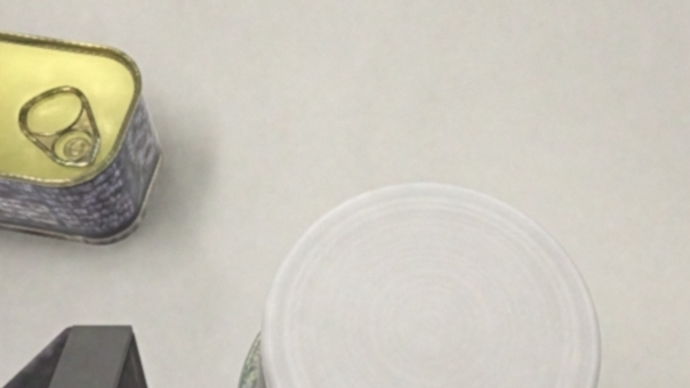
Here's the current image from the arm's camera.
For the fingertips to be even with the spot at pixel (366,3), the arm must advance 27.4 cm.
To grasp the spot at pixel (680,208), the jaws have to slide right.
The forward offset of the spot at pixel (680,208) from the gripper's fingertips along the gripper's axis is 17.7 cm.
